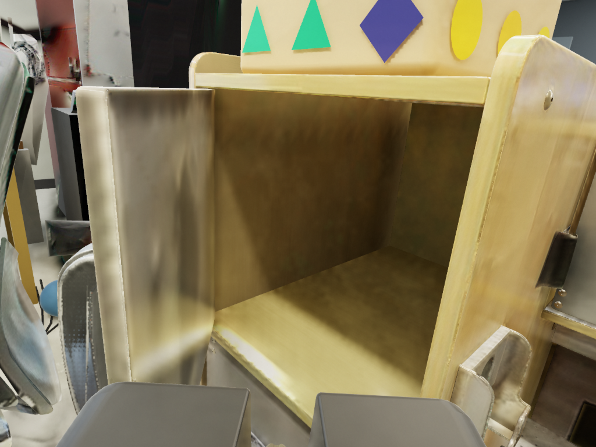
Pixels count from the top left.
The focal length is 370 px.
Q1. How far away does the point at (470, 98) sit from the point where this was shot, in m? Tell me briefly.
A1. Close to 0.171 metres.

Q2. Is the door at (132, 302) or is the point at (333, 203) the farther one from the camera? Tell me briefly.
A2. The point at (333, 203), by depth.

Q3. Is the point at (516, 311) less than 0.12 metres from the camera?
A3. No

